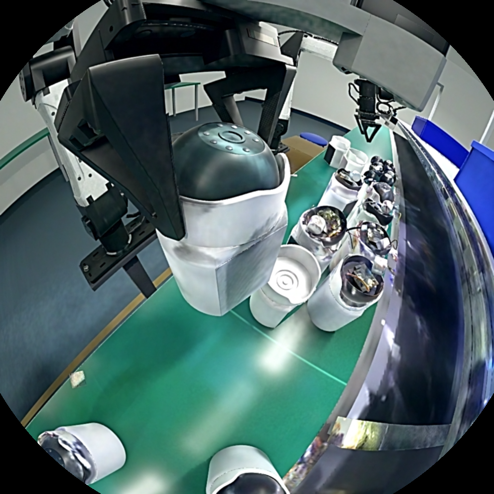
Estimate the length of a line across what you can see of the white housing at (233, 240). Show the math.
True size ~ 8.2 cm
Edges: (170, 268), (287, 218)
Size in pixels = sqrt((287 - 170)**2 + (268 - 218)**2) = 127 px
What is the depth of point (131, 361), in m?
0.250
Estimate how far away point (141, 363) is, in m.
0.252
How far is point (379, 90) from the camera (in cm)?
37.8
